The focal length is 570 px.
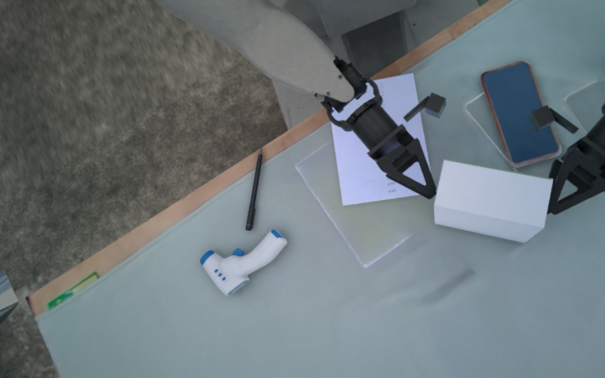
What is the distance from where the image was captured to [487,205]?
0.756m

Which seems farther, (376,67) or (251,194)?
(376,67)

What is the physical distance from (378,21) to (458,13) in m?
0.328

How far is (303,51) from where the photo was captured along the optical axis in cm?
82.4

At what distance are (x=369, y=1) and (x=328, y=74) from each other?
194mm

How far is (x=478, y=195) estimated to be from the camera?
0.761 metres

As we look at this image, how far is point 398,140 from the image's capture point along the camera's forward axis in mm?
845

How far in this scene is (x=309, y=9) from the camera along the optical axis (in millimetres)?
1239

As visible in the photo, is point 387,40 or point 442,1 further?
point 442,1

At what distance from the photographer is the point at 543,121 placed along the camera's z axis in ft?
2.620

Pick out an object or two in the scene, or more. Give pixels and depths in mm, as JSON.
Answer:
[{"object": "black pen", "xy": [249, 222], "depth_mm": 998}, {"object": "blue phone", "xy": [509, 116], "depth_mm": 933}]

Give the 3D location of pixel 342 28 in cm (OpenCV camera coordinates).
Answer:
(7.0, -28.1, 100.6)

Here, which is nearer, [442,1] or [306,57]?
[306,57]

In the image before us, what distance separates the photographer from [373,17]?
39.49 inches

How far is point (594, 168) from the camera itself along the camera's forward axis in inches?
29.64

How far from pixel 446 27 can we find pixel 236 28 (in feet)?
2.150

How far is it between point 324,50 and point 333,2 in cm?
13.8

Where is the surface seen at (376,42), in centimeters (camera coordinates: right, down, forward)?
(14.5, -28.8, 113.2)
